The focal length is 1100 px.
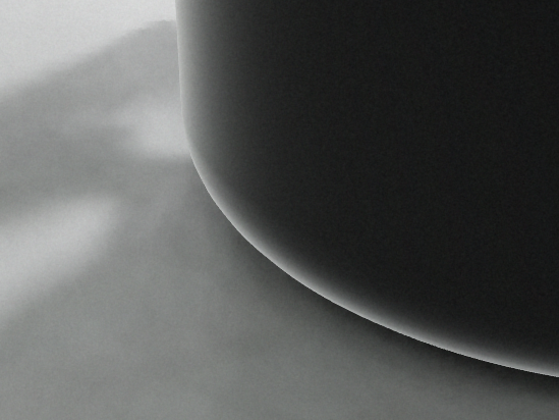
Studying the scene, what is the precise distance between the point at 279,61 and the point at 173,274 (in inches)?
2.02

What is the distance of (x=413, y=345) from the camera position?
17.0 cm

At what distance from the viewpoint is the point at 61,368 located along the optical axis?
164mm

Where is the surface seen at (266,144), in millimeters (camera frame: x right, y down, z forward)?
(-2, -9, 158)

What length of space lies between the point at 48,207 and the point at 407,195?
0.086 metres

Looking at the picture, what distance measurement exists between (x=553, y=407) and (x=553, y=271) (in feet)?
0.088

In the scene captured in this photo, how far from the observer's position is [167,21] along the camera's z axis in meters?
0.290

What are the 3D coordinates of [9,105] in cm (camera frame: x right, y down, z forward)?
(-6.1, -2.4, 24.5)

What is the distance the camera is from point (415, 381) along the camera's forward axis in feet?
0.534

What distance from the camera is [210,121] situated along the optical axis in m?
0.171

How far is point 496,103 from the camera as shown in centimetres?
13.2

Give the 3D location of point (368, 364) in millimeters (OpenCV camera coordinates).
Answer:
(13, 23, 166)

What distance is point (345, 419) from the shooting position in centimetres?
15.5

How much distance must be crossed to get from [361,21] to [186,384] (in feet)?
0.195

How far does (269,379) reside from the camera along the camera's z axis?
162 mm

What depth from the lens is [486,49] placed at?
129mm

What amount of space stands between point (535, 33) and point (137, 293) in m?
0.082
